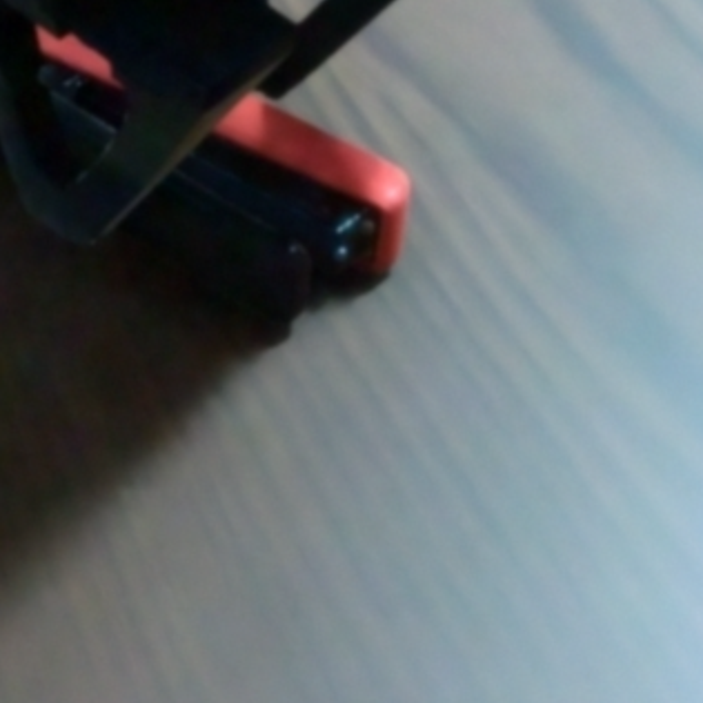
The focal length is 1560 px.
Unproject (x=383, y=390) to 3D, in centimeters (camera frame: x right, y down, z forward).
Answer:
(0.5, 0.7, 27.2)

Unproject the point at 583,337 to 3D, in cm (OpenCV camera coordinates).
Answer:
(4.1, -0.3, 28.7)

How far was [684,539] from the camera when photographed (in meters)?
0.25

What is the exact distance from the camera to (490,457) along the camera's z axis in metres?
0.26

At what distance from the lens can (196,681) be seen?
22.4 cm

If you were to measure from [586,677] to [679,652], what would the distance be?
0.01 meters

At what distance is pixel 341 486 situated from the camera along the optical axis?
0.26 metres

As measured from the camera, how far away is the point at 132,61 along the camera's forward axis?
0.20 metres

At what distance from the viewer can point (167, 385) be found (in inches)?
10.56

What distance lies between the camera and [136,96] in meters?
0.22

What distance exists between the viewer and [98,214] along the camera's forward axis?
0.26 meters

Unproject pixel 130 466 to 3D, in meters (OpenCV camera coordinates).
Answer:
(-0.036, 0.019, 0.254)

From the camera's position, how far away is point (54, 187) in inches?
10.32
